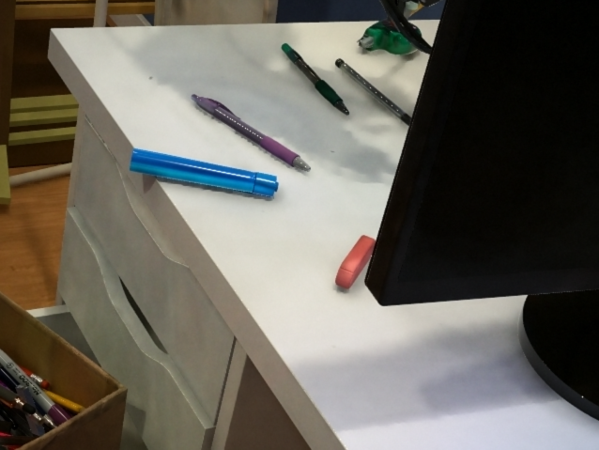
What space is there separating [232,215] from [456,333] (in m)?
0.200

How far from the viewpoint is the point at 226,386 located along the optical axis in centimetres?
89.9

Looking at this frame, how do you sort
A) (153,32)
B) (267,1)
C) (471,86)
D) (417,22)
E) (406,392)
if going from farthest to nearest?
(267,1) → (417,22) → (153,32) → (406,392) → (471,86)

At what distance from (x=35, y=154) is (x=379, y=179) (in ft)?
4.647

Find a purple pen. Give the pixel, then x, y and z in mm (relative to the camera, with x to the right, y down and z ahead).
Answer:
[249,132], at (-44, -80, 1006)

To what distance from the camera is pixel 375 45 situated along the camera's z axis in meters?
1.223

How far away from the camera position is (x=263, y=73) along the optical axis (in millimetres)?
1128

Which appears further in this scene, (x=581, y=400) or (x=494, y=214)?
(x=581, y=400)

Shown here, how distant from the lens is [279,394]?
0.784m

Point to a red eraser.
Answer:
[363, 246]

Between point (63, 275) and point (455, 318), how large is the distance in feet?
1.570

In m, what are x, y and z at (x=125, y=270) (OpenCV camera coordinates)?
(-0.158, 0.041, 1.048)

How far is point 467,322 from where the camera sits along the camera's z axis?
853mm

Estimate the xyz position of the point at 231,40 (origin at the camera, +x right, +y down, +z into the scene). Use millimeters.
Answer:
(-69, -188, 1175)

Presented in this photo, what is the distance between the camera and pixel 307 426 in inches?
29.69

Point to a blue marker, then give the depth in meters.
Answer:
(226,178), 0.924 meters

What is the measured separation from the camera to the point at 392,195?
638 mm

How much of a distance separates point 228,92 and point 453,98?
1.676ft

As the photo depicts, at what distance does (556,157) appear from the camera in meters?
0.647

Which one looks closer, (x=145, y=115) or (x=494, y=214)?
(x=494, y=214)
